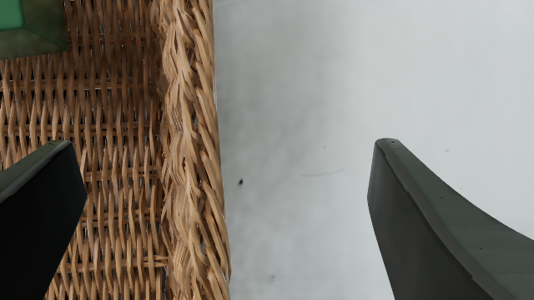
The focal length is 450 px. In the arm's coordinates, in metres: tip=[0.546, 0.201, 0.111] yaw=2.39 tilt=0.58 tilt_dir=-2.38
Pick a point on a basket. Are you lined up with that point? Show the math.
Basket: pixel (176, 91)
Where the gripper would land: (237, 156)
Offset right in the image: about -0.026 m
Offset up in the image: about 0.031 m
Image right, in the arm's axes = (cos(yaw), sin(yaw)) = (cos(2.39), sin(2.39)) = (-0.731, 0.683)
Image up, in the arm's axes = (-sin(yaw), cos(yaw)) = (-0.683, -0.731)
Move = offset right * image right + offset up * image up = -0.026 * (-0.731, 0.683) + 0.031 * (-0.683, -0.731) = (-0.002, -0.040) m
Target = tip + move = (0.546, 0.201) + (-0.002, -0.040) = (0.544, 0.161) m
Distance to move = sqrt((-0.002)^2 + (-0.040)^2) = 0.040 m
Lined up (within 0.02 m)? 0.040 >= 0.02, so no
